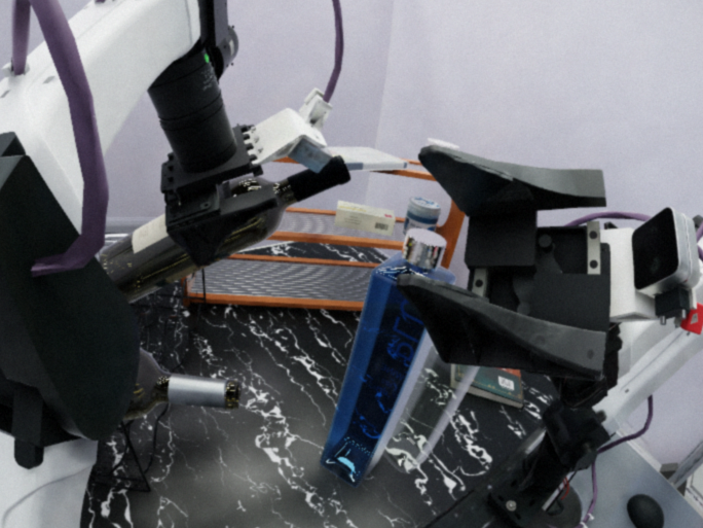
Quick one: depth of the pale box at [356, 217]? Tell me briefly.
Maybe 70.2cm.
Tell me if the spot at [384, 204] is farther away than the spot at [587, 308]. Return a boolean.
True
How far back from the lens is the spot at [657, 229]? Tell me briefly.
17.7cm from the camera.
The spot at [160, 61] is how far from the camera? Answer in a sentence.
It's roughly 17.4cm from the lens.
